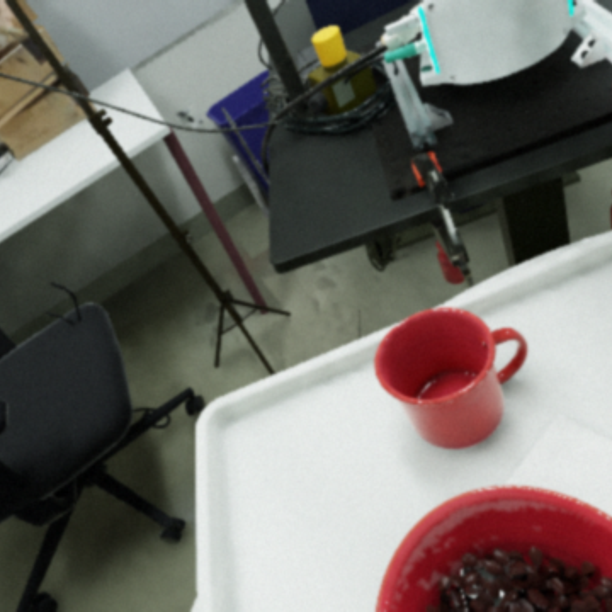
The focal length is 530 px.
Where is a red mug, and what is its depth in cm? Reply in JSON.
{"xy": [430, 352], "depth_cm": 45.4}
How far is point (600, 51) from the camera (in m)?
0.573
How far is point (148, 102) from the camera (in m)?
1.491
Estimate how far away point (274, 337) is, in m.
1.720
